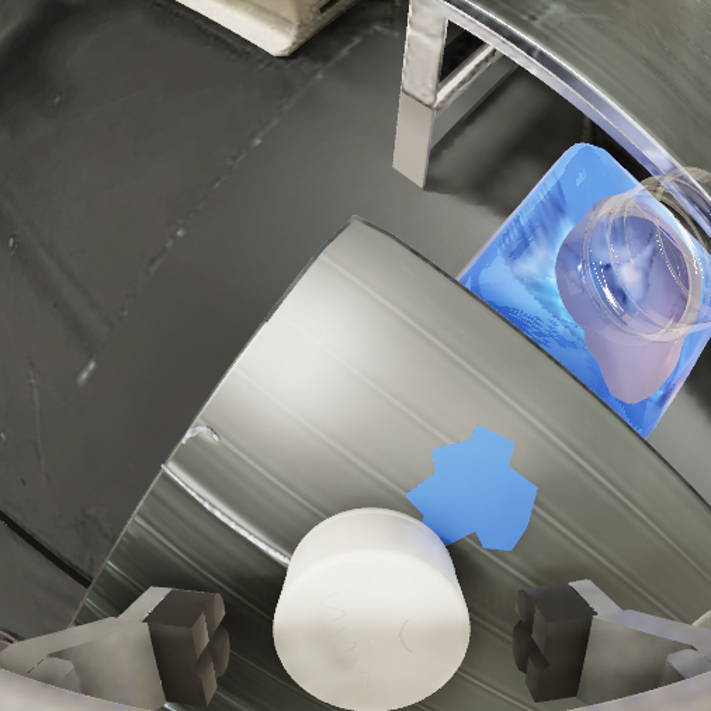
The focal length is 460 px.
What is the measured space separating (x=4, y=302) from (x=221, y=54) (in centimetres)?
23.2

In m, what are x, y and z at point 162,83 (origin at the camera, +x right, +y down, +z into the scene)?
(-0.135, -0.195, 0.272)

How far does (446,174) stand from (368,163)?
46 mm

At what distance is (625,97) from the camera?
10.7cm

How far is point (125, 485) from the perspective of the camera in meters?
0.26

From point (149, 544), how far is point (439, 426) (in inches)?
3.06

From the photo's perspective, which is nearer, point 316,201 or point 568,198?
point 568,198

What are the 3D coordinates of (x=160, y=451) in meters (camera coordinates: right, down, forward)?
(-0.118, 0.056, 0.260)

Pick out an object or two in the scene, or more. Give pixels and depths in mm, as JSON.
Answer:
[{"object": "white round cap", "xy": [363, 583], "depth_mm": 76}]

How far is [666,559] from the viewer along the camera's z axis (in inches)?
3.87

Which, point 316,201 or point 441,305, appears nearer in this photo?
point 441,305

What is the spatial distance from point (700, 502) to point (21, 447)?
0.37 meters

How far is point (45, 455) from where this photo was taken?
26.2cm

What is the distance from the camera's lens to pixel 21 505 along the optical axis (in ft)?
0.86

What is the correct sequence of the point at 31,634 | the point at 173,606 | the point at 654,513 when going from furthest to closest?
the point at 31,634, the point at 654,513, the point at 173,606

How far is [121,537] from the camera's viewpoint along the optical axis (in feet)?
0.34

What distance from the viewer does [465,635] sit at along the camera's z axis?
7.5 centimetres

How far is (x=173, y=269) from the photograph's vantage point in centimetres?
26.4
